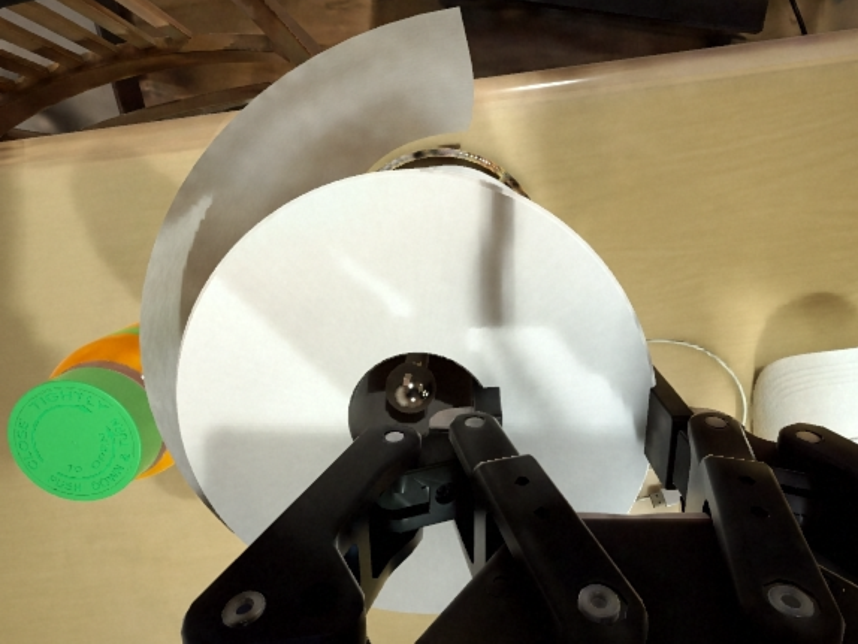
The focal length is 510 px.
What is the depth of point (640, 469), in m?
0.151
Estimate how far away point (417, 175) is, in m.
0.130
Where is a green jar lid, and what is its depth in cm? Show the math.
Position in the image: (73, 454)
Edge pixels: (56, 376), (112, 494)
Size in pixels = √((112 - 56)² + (494 - 376)²) = 131 px
True size ≈ 6.9 cm
Depth = focal length × true size / size in pixels = 510 × 6.9 / 131 = 26.9 cm
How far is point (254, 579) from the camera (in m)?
0.074
